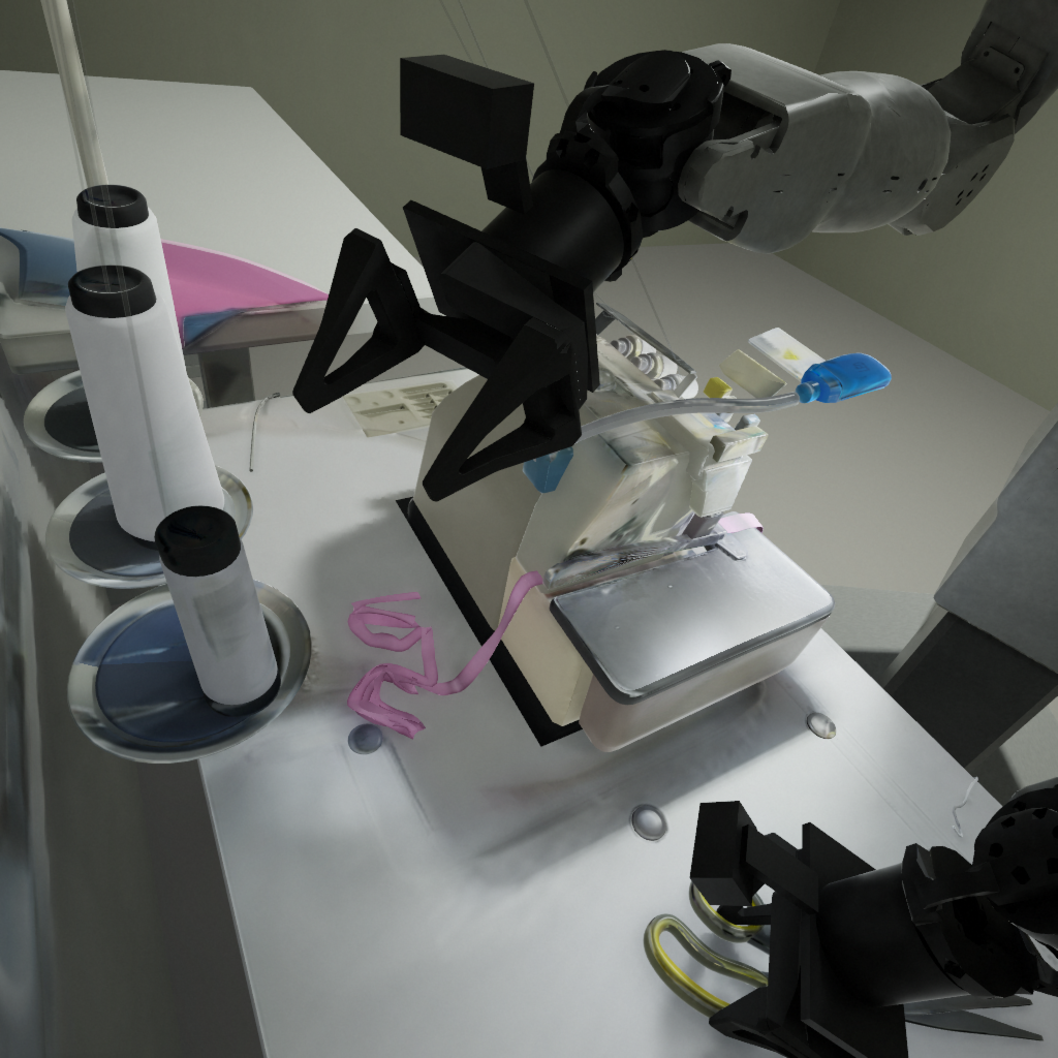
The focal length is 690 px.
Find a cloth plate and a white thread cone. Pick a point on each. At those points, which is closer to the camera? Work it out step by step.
Cloth plate: pixel (697, 650), depth ≈ 48.4 cm
White thread cone: pixel (231, 679), depth ≈ 37.5 cm
Comparison: 37.5 < 48.4
Closer: white thread cone
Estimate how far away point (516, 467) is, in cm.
54.1
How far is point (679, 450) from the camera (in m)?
0.47
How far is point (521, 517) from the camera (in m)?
0.53
